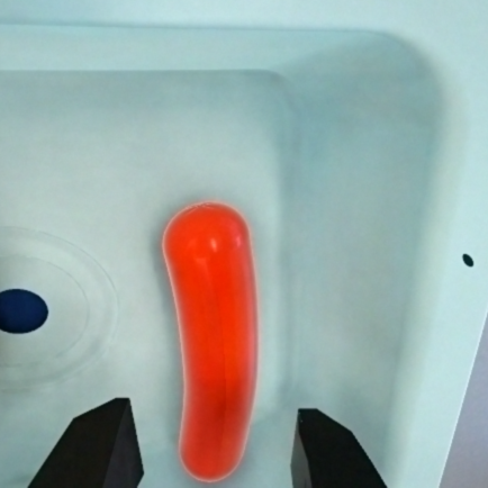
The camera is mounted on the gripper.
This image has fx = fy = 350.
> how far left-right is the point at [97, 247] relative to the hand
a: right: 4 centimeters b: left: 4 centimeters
b
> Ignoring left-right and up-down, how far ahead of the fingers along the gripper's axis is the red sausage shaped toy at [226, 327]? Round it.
2 centimeters.
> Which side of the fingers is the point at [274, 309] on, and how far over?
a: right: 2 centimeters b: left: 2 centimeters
a
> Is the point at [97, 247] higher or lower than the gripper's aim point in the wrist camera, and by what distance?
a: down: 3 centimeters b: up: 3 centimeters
b
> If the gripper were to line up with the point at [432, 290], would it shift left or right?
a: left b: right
b
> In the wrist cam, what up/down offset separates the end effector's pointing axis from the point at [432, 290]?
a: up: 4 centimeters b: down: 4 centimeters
a
